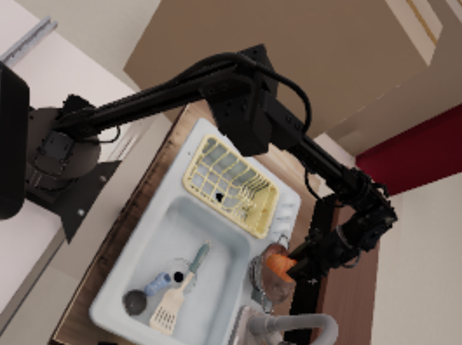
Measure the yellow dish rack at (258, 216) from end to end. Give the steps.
True size ≈ 18.9 cm
Edges: (191, 156), (273, 213)
Apparent size = √((273 − 191)² + (213 − 156)²) = 100 px
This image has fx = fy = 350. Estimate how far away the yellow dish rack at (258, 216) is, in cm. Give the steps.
Depth = focal length × true size ÷ apparent size = 350 × 18.9 ÷ 100 = 66.1 cm
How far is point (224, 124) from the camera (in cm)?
31.0
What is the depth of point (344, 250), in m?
0.519
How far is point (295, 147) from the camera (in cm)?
39.0
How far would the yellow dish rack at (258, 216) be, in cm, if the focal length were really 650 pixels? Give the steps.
Depth = focal length × true size ÷ apparent size = 650 × 18.9 ÷ 100 = 122.8 cm
